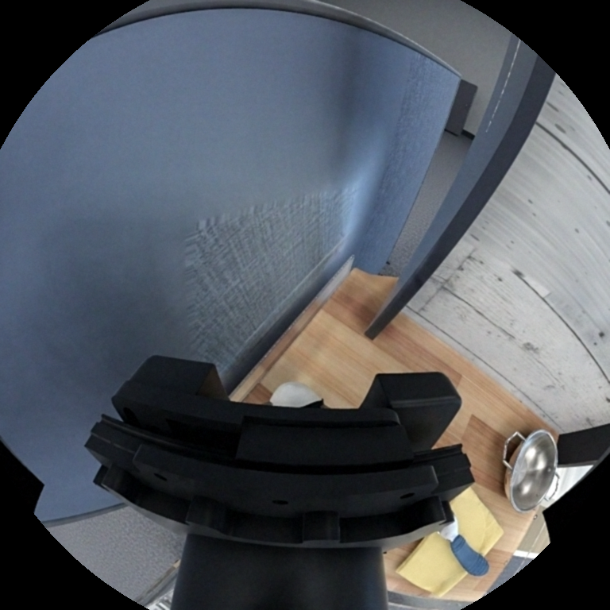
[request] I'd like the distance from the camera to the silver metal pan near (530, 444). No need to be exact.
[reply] Around 6 inches.
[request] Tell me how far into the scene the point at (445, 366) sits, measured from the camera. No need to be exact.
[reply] About 8 inches from the camera.
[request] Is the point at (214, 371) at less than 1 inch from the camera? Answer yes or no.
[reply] No.
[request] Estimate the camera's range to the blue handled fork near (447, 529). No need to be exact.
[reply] About 4 inches.
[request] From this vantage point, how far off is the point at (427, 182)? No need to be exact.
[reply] 57 inches or so.
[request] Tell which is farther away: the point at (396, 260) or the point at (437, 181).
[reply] The farther one is the point at (437, 181).
